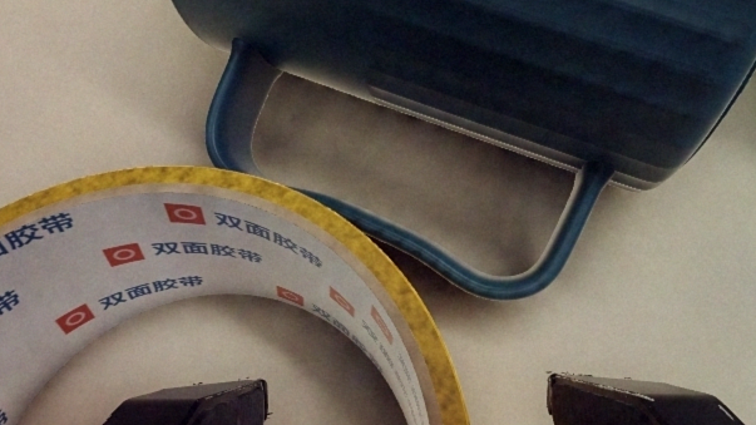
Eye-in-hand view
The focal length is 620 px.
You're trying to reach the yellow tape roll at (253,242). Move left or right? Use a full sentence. To center on the yellow tape roll at (253,242), the arm must translate left.
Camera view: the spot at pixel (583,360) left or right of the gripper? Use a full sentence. The spot at pixel (583,360) lies to the gripper's right.
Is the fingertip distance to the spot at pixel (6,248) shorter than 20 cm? yes
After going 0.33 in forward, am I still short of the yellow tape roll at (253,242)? yes
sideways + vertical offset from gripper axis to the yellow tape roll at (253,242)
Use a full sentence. To line the gripper up with the yellow tape roll at (253,242) in its own frame, it should move 0.023 m left and 0.016 m up.
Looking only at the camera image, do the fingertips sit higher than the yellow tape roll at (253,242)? No.
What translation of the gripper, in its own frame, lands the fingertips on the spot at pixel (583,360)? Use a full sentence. The fingertips will meet the spot at pixel (583,360) after a gripper-frame move of 0.036 m right, 0.010 m down and 0.031 m forward.
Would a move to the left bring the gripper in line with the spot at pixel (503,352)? no
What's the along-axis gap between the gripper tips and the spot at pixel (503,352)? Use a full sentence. In the pointing direction, the distance still to close between the jaws and the spot at pixel (503,352) is 0.032 m.
